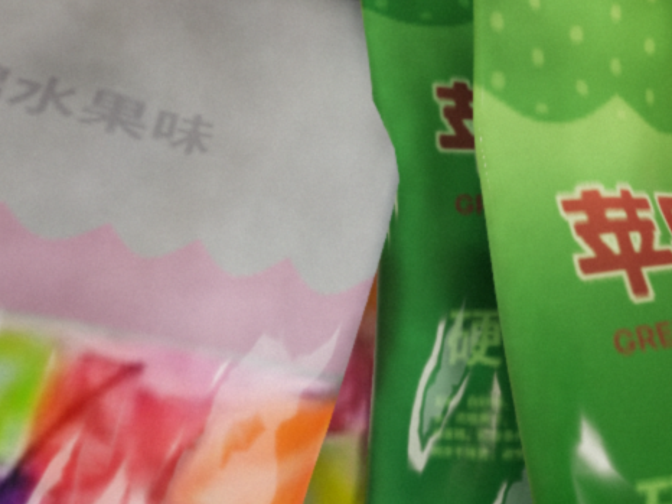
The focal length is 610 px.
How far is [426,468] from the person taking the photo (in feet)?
0.39

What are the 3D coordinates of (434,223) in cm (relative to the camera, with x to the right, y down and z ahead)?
(2.0, -0.6, 12.4)

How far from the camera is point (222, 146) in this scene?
0.13 metres

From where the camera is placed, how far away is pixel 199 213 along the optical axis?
0.386 ft

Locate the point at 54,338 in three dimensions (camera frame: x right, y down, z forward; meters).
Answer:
(-0.050, 0.015, 0.111)

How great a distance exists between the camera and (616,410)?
3.67 inches

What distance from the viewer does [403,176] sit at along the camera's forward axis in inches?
4.97

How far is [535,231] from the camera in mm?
101

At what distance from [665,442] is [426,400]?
0.146ft

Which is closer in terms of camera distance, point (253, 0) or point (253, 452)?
point (253, 452)

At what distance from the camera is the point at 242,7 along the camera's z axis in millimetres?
136

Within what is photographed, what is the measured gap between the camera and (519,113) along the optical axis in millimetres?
104

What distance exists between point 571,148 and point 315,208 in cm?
4.9

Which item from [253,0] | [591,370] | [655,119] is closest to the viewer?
[591,370]

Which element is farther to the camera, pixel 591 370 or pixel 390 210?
pixel 390 210

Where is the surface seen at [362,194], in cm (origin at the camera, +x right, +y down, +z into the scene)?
(0.5, -1.2, 12.3)

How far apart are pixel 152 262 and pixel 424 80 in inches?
2.62

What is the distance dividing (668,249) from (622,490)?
4.2cm

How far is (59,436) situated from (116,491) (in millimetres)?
14

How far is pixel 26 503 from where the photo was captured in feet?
0.34

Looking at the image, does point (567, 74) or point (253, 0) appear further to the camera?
point (253, 0)

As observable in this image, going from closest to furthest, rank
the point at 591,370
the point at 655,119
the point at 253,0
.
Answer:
the point at 591,370
the point at 655,119
the point at 253,0

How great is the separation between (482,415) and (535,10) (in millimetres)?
75
